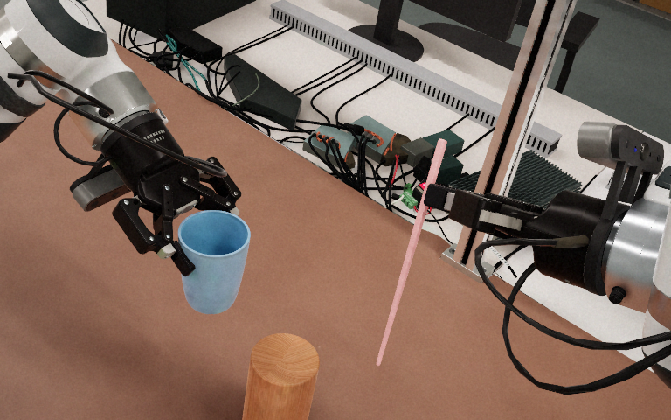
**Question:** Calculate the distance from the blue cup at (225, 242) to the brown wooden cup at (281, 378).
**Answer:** 6.6 in

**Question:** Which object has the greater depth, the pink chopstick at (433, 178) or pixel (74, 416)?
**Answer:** pixel (74, 416)

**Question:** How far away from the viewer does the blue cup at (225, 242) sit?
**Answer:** 36.3 in

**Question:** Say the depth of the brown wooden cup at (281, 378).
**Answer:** 35.3 in

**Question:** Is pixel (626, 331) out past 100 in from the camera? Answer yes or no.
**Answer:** no

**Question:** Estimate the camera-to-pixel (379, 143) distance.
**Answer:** 60.6 in

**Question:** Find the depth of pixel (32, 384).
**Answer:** 38.9 in

